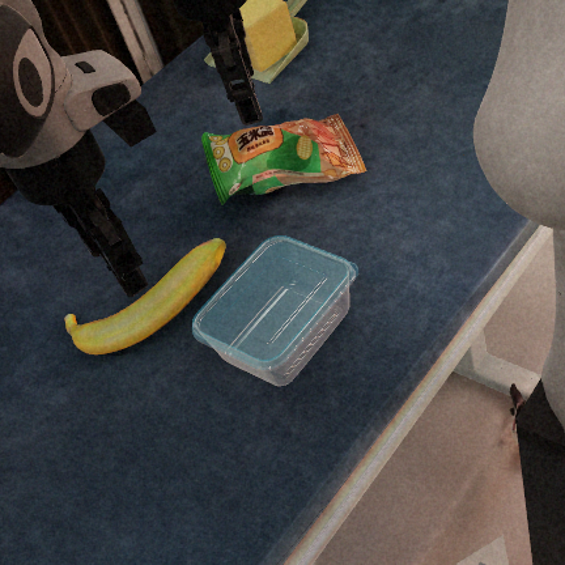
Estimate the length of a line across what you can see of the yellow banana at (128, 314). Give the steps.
True size ≈ 16.2 cm
Edges: (74, 343), (218, 267)
Size in the image = √((218 − 74)² + (343 − 267)²) = 163 px
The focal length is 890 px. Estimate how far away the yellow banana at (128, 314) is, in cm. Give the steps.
Distance = focal length × true size ÷ size in the image = 890 × 16.2 ÷ 163 = 88.5 cm
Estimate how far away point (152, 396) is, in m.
0.859
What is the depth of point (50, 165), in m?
0.708
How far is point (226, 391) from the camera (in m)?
0.848
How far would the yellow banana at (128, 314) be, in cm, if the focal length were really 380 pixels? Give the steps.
Distance = focal length × true size ÷ size in the image = 380 × 16.2 ÷ 163 = 37.8 cm
